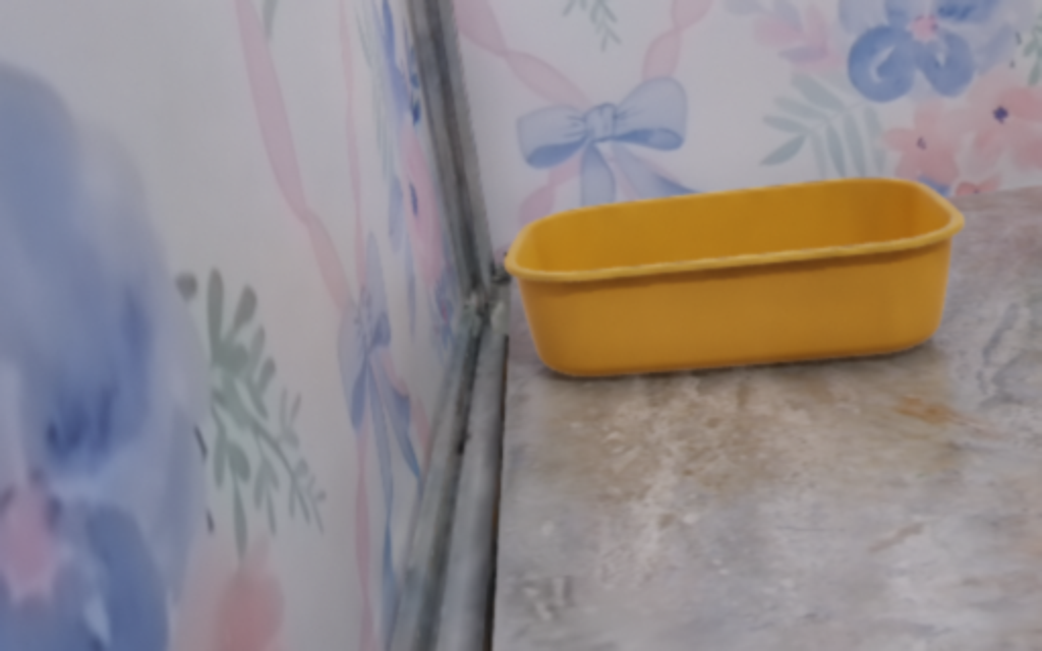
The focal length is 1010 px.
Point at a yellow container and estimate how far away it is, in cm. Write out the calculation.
Position in the image: (579, 287)
Endpoints: (521, 294), (950, 258)
Span in the image = sqrt((950 - 521)^2 + (294 - 258)^2) = 431 px
Real span: about 22.0 cm
Depth = focal length * real span / span in the image = 1010 * 22.0 / 431 = 51.6 cm
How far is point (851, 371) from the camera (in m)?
0.520
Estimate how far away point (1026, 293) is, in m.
0.592
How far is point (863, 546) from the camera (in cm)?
36.8
